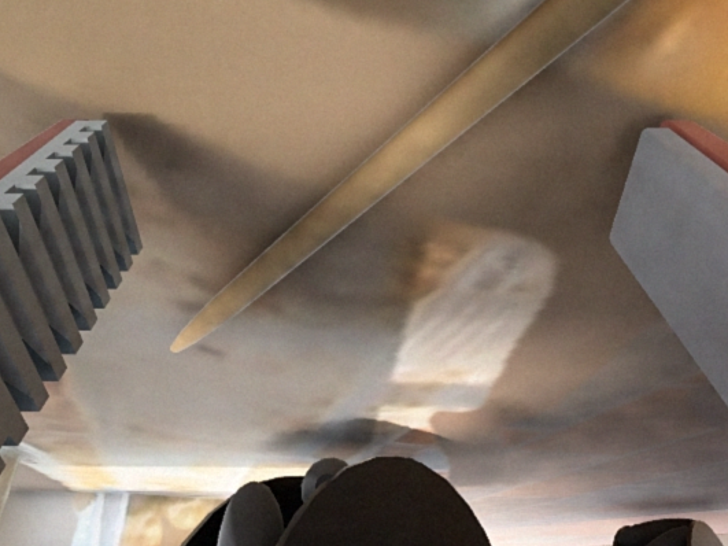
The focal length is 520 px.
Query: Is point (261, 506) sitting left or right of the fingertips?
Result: left
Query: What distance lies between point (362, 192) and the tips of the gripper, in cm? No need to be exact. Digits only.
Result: 1
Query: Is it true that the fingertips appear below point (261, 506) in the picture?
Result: no
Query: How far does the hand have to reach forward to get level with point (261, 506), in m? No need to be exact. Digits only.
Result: 0.04
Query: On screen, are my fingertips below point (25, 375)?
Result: no
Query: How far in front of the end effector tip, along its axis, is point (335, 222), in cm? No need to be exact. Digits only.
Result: 1
